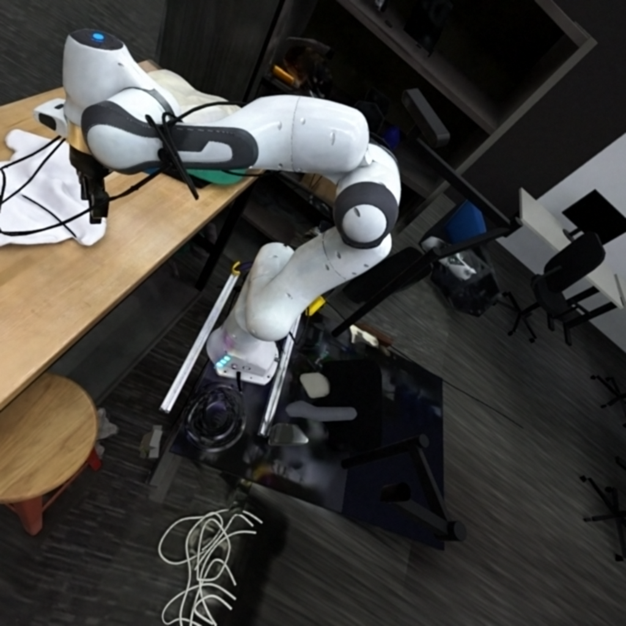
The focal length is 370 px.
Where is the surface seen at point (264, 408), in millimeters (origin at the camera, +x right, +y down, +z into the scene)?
(-142, 280, 1073)

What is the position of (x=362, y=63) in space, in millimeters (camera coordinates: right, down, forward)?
(246, -1228, 1805)

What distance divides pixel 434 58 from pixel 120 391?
2032 mm

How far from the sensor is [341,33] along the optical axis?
175.8cm

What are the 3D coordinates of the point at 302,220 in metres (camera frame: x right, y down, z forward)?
(-0.066, -0.606, 2.396)

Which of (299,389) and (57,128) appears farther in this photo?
(299,389)

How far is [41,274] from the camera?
2.812ft

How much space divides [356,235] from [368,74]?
165.4cm

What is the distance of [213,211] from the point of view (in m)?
1.214

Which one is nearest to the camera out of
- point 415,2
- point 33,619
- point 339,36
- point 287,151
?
point 287,151

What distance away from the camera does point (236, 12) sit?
1445mm

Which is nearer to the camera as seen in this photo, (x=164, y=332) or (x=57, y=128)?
(x=57, y=128)

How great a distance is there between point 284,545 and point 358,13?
2.293m

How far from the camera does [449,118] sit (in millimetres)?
1819

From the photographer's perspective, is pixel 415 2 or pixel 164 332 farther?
pixel 164 332

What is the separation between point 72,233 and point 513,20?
6.058 feet

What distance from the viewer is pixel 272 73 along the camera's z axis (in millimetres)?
1676

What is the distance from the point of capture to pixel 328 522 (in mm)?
1943

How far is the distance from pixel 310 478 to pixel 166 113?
939 mm

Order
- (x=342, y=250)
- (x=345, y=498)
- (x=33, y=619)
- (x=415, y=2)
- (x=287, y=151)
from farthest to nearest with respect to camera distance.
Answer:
(x=415, y=2) > (x=33, y=619) > (x=345, y=498) > (x=342, y=250) > (x=287, y=151)

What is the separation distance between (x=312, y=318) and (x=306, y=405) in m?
0.360

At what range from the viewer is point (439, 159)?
0.882 meters

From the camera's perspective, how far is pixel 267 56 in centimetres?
154.8
